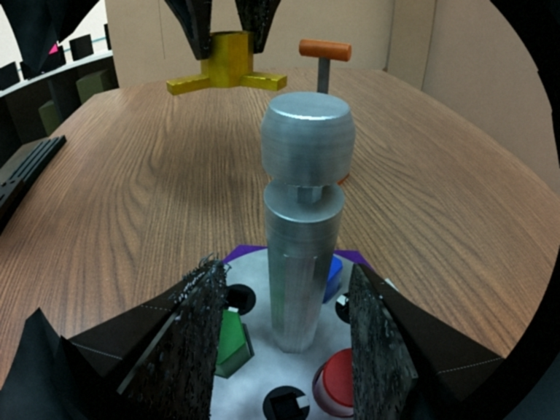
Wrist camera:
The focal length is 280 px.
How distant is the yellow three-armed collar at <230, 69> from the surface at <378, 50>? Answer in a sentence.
That's roughly 672 mm.
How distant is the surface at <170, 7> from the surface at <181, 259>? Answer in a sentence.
That's roughly 186 mm.
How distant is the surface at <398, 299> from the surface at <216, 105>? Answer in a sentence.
That's roughly 452 mm.
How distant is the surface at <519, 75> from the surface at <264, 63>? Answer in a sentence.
That's roughly 573 mm.
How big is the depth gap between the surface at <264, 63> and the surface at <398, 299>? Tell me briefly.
Close to 582 mm.
